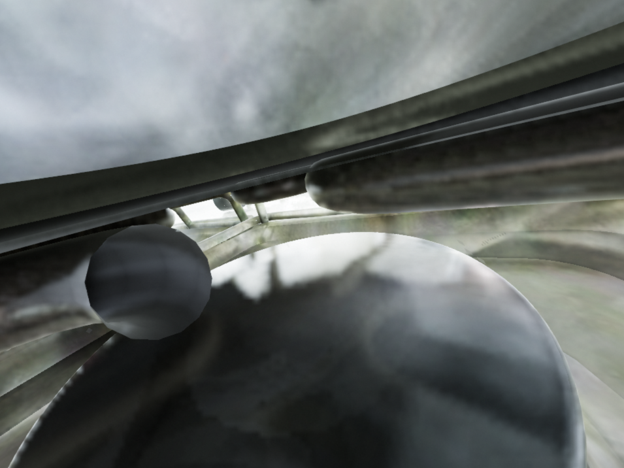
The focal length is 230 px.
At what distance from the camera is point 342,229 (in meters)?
0.147

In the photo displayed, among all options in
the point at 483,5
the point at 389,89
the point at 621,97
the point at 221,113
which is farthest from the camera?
the point at 221,113

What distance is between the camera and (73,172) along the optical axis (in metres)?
0.075

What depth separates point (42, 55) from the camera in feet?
0.235

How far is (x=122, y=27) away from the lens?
81 mm

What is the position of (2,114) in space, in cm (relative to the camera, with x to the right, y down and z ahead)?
(-9.1, -3.5, 6.6)

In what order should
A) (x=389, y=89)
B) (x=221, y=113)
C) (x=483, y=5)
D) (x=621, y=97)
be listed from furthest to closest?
(x=221, y=113), (x=389, y=89), (x=483, y=5), (x=621, y=97)

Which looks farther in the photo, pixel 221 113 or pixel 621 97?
pixel 221 113

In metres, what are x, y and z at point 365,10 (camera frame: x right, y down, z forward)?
(0.017, -0.069, 0.072)

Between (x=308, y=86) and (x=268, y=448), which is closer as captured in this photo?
(x=268, y=448)

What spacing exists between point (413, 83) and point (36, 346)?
6.66 inches

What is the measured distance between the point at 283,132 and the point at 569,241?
0.387 feet

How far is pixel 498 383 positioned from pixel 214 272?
0.226ft

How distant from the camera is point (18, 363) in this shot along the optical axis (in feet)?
0.278

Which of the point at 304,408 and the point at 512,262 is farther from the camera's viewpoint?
the point at 512,262

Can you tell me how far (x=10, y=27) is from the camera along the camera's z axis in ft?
0.221

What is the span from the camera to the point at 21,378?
8.4 cm

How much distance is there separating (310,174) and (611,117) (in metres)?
0.025

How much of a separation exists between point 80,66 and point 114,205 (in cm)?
4.8

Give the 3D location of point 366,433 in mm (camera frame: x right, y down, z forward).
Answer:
(5, 18, 20)

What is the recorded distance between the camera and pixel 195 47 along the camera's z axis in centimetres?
8.8

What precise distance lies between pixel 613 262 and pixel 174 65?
0.552 ft

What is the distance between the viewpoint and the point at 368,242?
0.061 m
